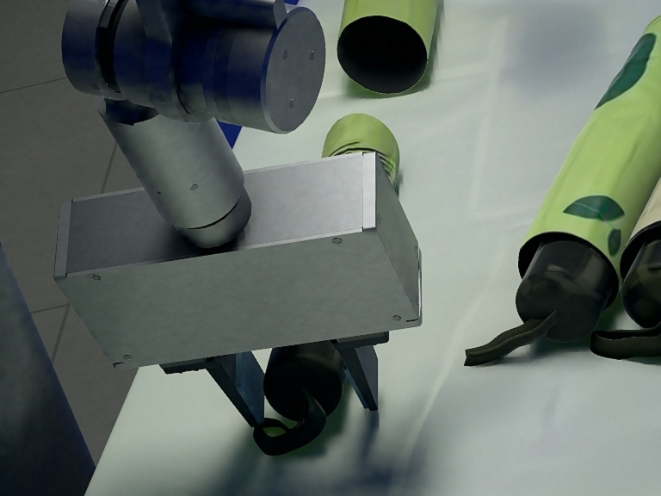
Operator: distance camera point (x=610, y=154)
(Unit: metres) Round it.
Robot: 1.3 meters, roughly.
Operator: Give me the depth of point (x=5, y=279). (Unit: metres) Round it.
Robot: It's roughly 1.3 meters from the lens.
Operator: camera to point (x=646, y=182) distance pls
(Unit: metres) Round it.
Robot: That's 1.3 meters.
Operator: If you measured straight from point (x=5, y=279) to point (x=557, y=335) with a ruler, what would you get? (Unit: metres) Round it.
Robot: About 0.3 meters apart.
Operator: The folded umbrella at (x=574, y=299) closer than 2.7 meters to the lens? (Y/N)
Robot: Y
Operator: Point (x=589, y=207) is how far from the camera? (Unit: metres) Round it.
Robot: It's 1.3 meters away.
Operator: Say the depth of point (x=557, y=335). (Unit: metres) Round it.
Robot: About 1.3 meters.
Operator: Estimate how far from the lens point (x=294, y=434) is. (Unit: metres) Round it.
Robot: Roughly 1.3 meters.
